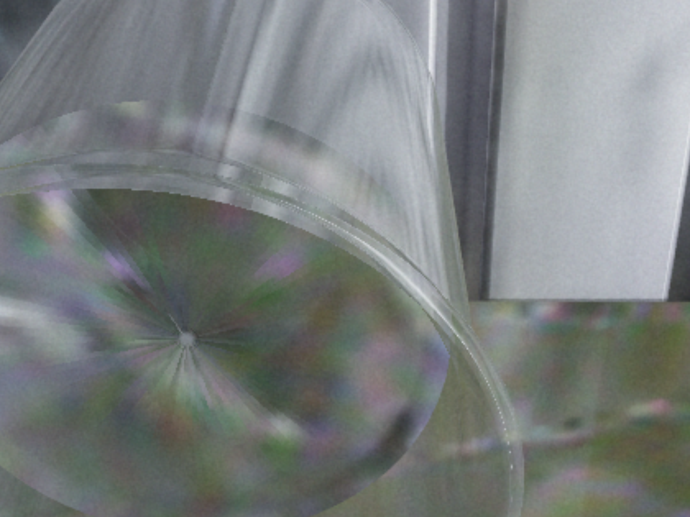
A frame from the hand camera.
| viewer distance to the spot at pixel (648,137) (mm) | 170 |
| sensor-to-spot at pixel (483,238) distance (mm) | 183 |
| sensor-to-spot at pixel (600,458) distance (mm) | 206 |
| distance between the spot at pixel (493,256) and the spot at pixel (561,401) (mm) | 34 |
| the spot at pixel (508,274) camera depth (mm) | 185 |
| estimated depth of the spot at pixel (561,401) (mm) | 198 |
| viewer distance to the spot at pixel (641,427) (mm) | 202 |
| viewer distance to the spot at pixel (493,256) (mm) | 183 |
